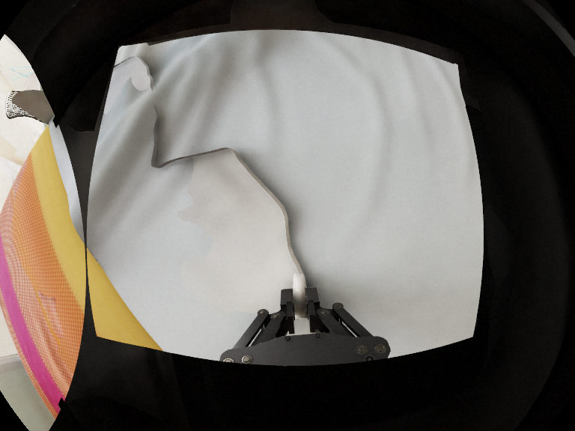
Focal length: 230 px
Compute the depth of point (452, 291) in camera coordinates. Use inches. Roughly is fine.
7 inches
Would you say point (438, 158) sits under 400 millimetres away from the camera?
yes
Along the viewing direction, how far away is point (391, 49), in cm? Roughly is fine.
23 centimetres
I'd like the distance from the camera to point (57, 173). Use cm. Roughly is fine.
21 centimetres
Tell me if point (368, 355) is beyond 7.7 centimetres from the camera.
yes
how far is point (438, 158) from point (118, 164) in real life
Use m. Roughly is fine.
0.33 metres
